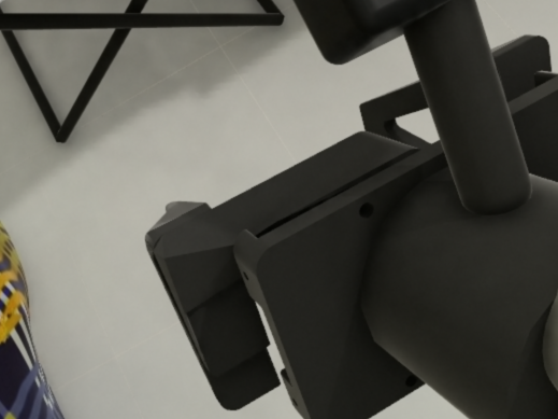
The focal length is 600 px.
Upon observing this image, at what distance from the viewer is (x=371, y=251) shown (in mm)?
153

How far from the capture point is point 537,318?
0.381 feet

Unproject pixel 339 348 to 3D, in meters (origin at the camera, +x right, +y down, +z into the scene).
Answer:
(0.015, 0.036, 0.159)

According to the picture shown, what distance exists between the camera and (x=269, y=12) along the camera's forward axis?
891 mm

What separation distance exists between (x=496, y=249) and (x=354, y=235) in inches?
1.28

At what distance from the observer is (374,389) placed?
17.1 cm

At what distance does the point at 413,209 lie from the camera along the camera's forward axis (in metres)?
0.15

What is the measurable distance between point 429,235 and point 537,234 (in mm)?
22

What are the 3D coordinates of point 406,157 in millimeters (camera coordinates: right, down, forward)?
(31, -13, 157)

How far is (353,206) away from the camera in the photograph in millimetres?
147

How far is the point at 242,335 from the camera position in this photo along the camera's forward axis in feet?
0.56

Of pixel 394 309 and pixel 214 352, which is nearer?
pixel 394 309

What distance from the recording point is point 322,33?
125 mm

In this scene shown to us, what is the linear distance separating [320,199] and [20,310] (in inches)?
22.23

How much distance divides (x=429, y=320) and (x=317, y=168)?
0.05m

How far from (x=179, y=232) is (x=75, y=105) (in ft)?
2.37

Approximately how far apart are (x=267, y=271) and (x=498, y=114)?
0.189 feet

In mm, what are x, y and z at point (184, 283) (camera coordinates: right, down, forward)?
(-24, 19, 152)

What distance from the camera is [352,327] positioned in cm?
15.9
